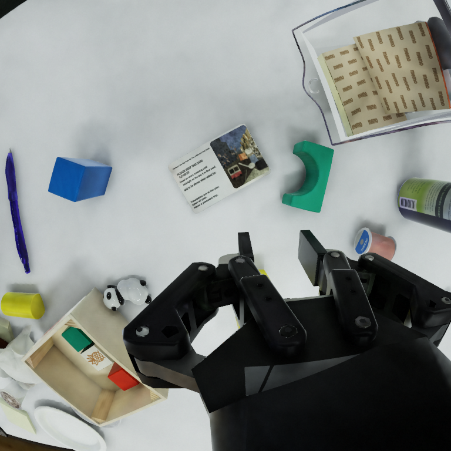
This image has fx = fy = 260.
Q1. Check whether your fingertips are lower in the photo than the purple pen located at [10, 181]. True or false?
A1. True.

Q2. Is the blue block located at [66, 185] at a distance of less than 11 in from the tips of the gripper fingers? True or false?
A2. true

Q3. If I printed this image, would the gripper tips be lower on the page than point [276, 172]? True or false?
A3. True.

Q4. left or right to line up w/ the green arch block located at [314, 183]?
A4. Hmm, right.

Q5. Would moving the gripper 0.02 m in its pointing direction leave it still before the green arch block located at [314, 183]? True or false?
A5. true

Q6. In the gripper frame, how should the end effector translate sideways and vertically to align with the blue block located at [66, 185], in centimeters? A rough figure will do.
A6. The in-plane displacement from the gripper axis to the blue block located at [66, 185] amounts to 16 cm left and 4 cm up.

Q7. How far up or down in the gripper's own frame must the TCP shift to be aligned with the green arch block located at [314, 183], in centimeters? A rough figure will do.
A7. The gripper's vertical error to the green arch block located at [314, 183], expressed in its own frame, is 3 cm up.

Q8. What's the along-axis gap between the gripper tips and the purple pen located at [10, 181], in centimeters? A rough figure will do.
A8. The purple pen located at [10, 181] is 7 cm ahead.

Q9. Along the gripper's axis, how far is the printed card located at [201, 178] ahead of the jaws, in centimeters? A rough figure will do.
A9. About 8 cm.

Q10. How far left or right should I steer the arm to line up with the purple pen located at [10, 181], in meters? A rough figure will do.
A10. 0.28 m left or so.

